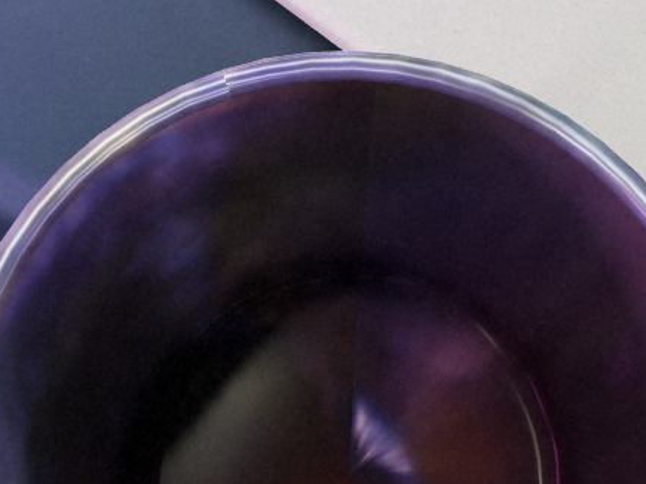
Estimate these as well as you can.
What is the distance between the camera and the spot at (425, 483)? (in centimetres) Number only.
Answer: 14.3
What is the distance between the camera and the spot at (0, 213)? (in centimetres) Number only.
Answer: 21.6
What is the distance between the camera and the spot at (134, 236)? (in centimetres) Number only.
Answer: 11.4
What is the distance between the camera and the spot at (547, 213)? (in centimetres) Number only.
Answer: 11.4
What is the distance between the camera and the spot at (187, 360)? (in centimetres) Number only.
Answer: 14.9
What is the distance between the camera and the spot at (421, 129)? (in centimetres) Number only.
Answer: 11.3
